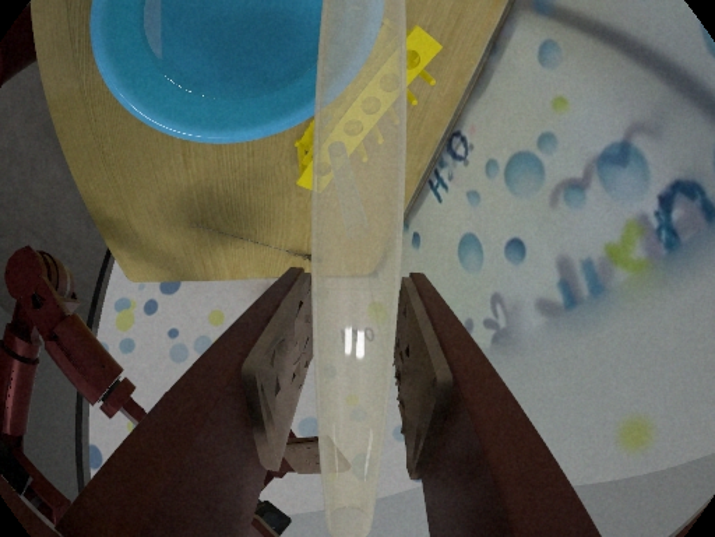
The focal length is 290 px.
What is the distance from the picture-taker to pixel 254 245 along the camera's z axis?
0.54 meters

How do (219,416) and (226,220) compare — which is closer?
(219,416)

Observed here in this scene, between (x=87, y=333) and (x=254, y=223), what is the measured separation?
1.083 feet

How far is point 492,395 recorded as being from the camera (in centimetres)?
2.7

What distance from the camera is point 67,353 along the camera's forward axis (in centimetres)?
19.5

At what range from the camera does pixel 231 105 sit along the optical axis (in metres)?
0.28

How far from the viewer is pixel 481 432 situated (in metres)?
0.02

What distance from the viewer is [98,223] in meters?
0.38

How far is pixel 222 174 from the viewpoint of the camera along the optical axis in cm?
38.7

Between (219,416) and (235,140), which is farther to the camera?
(235,140)

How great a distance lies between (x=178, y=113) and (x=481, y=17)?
375 millimetres

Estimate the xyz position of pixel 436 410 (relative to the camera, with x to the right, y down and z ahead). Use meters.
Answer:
(0.010, 0.017, 0.031)

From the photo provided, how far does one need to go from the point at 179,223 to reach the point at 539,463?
545 millimetres

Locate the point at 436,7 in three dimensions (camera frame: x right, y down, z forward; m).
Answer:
(0.093, -0.306, 0.236)

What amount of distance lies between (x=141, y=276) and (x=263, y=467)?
0.68 m

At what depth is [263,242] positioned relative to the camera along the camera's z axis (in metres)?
0.54

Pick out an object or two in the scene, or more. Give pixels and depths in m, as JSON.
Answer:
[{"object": "clear test tube", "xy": [345, 281], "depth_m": 0.055}]

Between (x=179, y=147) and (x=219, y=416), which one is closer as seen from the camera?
(x=219, y=416)
